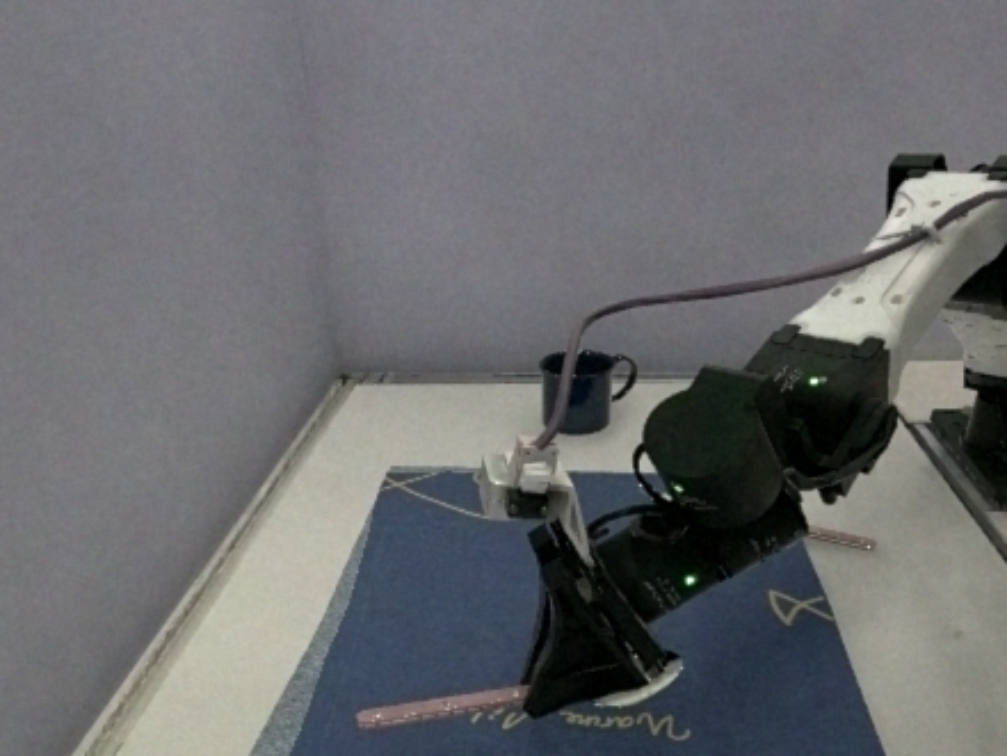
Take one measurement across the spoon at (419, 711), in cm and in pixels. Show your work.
True size ~ 11.0 cm
Edges: (358, 721), (524, 695)
Apparent size = sqrt((524 - 358)**2 + (721 - 695)**2) = 168 px
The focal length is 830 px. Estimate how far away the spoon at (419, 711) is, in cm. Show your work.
Depth = focal length * true size / apparent size = 830 * 11.0 / 168 = 54.3 cm
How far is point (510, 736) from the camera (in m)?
0.601
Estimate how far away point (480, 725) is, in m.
0.614
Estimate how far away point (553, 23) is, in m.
1.029
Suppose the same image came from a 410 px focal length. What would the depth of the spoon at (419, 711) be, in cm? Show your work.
Depth = focal length * true size / apparent size = 410 * 11.0 / 168 = 26.8 cm
